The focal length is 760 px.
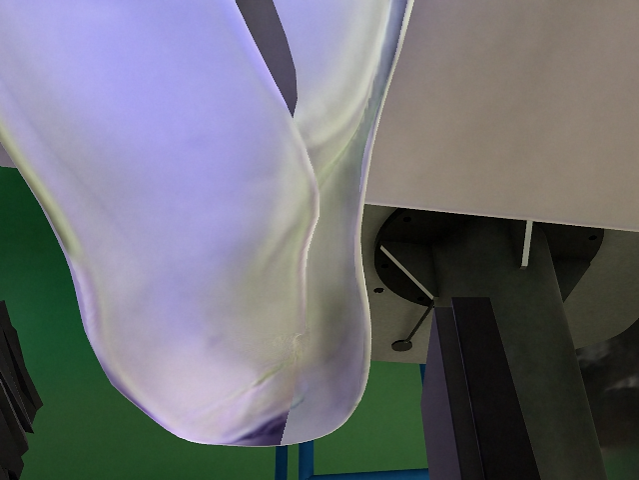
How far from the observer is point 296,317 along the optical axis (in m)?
0.206

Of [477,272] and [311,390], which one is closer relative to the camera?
[311,390]

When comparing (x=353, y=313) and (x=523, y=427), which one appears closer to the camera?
(x=523, y=427)

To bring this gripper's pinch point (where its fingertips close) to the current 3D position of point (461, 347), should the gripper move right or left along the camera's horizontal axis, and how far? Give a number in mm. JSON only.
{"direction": "right", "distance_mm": 39}

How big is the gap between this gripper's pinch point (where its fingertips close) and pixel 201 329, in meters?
0.077

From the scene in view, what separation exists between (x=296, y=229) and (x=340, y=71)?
45 millimetres

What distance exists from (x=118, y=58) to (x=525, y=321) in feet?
2.061

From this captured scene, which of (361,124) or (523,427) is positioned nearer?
(523,427)

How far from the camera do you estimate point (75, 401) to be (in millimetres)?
1910

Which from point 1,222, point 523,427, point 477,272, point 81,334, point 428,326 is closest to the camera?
point 523,427

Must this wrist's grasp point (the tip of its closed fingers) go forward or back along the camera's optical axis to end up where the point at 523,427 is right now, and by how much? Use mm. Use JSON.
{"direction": "back", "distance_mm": 29}

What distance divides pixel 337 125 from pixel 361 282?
48mm

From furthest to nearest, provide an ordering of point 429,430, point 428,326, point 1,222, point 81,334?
point 81,334, point 1,222, point 428,326, point 429,430

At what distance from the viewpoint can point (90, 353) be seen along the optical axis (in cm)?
170.7

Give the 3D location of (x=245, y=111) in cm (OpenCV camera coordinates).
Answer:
(-1.5, -2.5, 15.1)

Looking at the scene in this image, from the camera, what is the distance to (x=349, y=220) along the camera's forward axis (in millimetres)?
186

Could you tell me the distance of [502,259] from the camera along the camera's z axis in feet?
2.484

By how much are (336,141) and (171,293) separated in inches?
2.55

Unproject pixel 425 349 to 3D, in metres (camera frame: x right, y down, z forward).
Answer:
(0.146, 0.150, 1.044)

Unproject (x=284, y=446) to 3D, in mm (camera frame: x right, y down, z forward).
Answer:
(-62, 363, 1340)

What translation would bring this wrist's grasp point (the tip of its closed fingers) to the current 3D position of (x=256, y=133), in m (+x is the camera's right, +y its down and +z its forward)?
(0.004, -0.042, 0.017)

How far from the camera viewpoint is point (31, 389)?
0.140 meters

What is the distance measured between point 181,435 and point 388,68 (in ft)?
0.420

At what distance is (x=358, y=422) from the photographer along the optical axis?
2073 mm

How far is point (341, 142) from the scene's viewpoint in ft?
0.521

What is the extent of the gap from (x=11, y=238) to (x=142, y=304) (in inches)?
49.73

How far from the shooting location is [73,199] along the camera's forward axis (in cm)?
15.9
